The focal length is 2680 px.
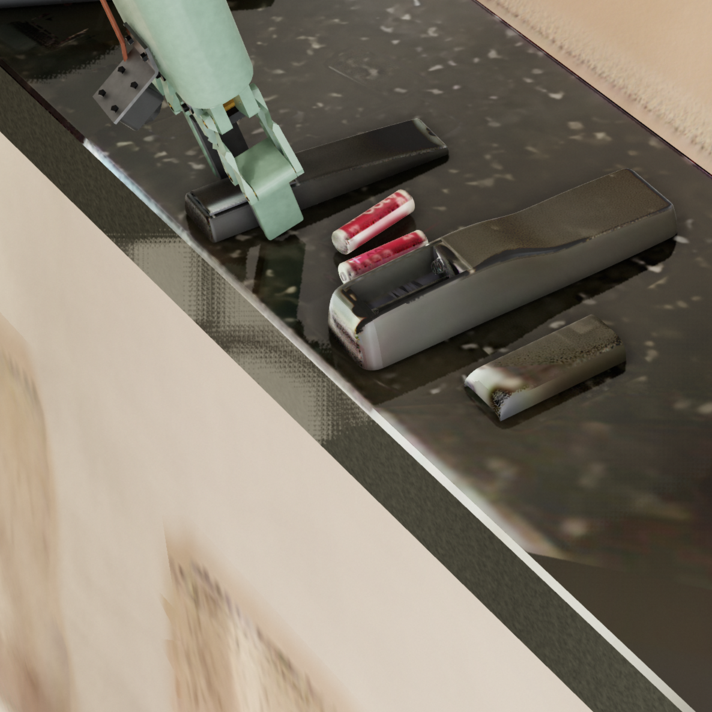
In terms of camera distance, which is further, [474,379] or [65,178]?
[65,178]

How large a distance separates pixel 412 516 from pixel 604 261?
0.178 m

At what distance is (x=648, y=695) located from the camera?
1225 mm

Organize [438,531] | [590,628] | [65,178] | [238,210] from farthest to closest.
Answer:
[65,178]
[238,210]
[438,531]
[590,628]

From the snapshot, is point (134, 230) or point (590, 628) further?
point (134, 230)

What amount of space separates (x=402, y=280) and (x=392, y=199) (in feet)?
0.241

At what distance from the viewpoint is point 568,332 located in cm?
137.5

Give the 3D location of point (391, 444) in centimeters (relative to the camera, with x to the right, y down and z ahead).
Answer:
(1.8, 4.5, 135.3)

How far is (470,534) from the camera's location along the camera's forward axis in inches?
51.85

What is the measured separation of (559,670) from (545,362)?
162 mm

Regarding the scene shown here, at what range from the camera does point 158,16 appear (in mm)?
1323

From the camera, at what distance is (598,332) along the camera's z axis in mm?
1374

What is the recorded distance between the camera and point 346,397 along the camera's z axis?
54.22 inches

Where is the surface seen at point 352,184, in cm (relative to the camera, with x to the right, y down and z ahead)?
(-0.2, -9.5, 149.1)

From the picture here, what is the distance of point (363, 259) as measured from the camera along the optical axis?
4.682 feet

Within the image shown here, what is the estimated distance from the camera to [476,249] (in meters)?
1.400

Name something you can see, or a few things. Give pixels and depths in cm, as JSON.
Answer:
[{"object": "red battery", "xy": [370, 218], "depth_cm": 145.3}, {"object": "large dark grey handset", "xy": [394, 301], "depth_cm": 139.2}, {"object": "slim black remote", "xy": [346, 157], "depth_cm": 149.6}, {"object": "dark grey battery cover", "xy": [505, 377], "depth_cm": 135.3}]

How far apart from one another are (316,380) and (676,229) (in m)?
0.215
